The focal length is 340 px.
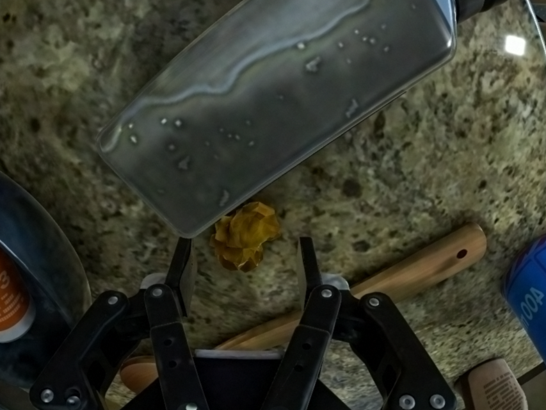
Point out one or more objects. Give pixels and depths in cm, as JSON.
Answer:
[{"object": "wooden spoon", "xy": [461, 253], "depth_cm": 19.7}, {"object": "crumpled wrapper", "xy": [249, 221], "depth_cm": 17.0}, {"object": "grey spice grinder", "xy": [232, 95], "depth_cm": 9.6}]

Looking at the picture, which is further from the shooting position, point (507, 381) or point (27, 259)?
point (507, 381)

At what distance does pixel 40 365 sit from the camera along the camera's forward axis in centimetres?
19.1

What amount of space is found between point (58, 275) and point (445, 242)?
218 mm

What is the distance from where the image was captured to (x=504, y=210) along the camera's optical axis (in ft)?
0.64

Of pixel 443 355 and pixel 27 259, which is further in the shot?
pixel 443 355

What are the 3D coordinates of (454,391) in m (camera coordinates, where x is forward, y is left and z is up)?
(0.334, -0.229, -0.230)

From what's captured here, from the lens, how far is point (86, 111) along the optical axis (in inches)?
5.79

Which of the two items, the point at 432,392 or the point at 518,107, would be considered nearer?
the point at 432,392

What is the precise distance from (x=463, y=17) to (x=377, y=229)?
128 millimetres

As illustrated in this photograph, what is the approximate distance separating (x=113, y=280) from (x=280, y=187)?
12.9cm

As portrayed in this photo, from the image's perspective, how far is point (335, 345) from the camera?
0.828ft

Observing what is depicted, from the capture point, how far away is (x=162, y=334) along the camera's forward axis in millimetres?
102

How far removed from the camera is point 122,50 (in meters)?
0.13

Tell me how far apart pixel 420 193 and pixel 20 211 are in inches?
8.33

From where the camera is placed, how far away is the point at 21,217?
4.95 inches

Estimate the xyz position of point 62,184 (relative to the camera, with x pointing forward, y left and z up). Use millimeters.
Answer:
(166, 120, 12)

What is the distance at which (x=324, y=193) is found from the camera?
0.18m
